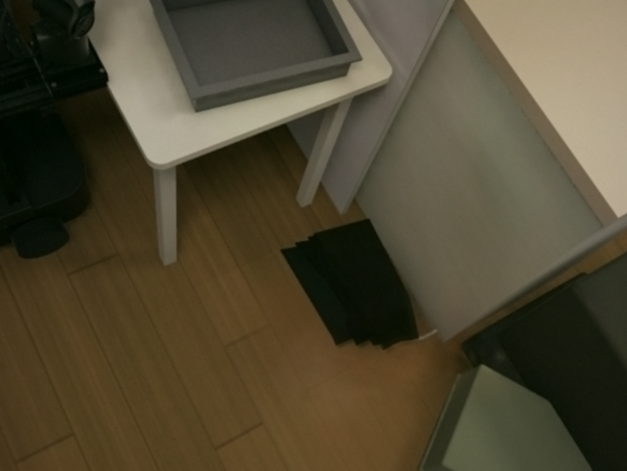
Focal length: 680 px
Tell me the distance from the viewpoint to the spot at (419, 228). (Unit: feet) Reply in plain English.
The spot at (419, 228) is at a depth of 6.5 ft.
Where along the depth axis is the spot at (75, 408), counting from the camera? (Unit: feet) Reply in plain English.
The distance from the camera to the spot at (75, 408) is 6.2 ft.
Answer this for the image: the tub located at (215, 15) closer to the camera than the spot at (311, 180)? Yes or no?
Yes.
i need the depth for the spot at (166, 407)
(Unit: feet) Reply in plain English.
The spot at (166, 407) is at a depth of 6.3 ft.
Is the spot at (205, 166) further away from the camera than the spot at (506, 261)? Yes or no?
Yes.
Estimate the distance between the camera and the spot at (497, 372). (Unit: feet) Reply in plain English.
The distance between the lens and the spot at (497, 372) is 6.6 ft.
